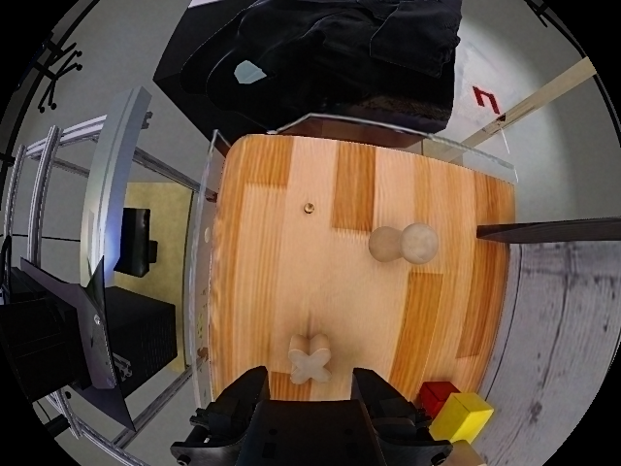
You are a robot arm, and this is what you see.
Compared to pixel 134,246, how much farther from the lens is pixel 366,67? (Unit: mm) Number only.
Answer:
43
Determine the additional camera distance of pixel 502,215 over the yellow block located at 467,423. (Unit: mm) Number only.
Answer:
67
please estimate depth for pixel 171,254
(Unit: mm) Number only.
Answer:
513
Which of pixel 217,47 and pixel 399,97 is at the greater distance from the camera?
Answer:
pixel 399,97
Measure how far pixel 134,246 and the yellow block located at 467,423 are from each other. (Unit: mm) Number only.
Answer:
301
Estimate the distance between the camera and pixel 360,17. (Unit: mm) Number only.
Answer:
175
Distance from pixel 399,97 to pixel 360,17? (Unit: mm) Number only.
Answer:
133
